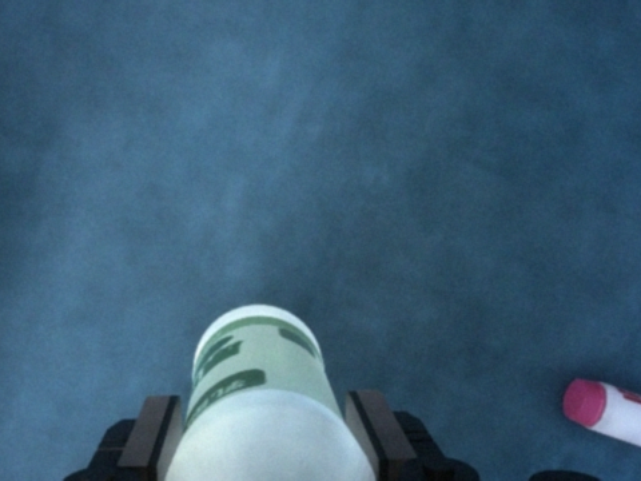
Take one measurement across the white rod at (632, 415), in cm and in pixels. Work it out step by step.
Physical size: about 1.5 cm
Opposite edges: (624, 440), (639, 395)
Apparent size = sqrt((639 - 624)^2 + (440 - 395)^2) = 47 px
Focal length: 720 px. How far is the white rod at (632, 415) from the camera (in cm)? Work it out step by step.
Distance = focal length * physical size / apparent size = 720 * 1.5 / 47 = 23.0 cm
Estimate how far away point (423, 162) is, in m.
0.236
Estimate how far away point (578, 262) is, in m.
0.240
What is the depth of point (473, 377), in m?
0.244
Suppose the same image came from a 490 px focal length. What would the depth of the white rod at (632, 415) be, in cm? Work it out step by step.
Distance = focal length * physical size / apparent size = 490 * 1.5 / 47 = 15.6 cm
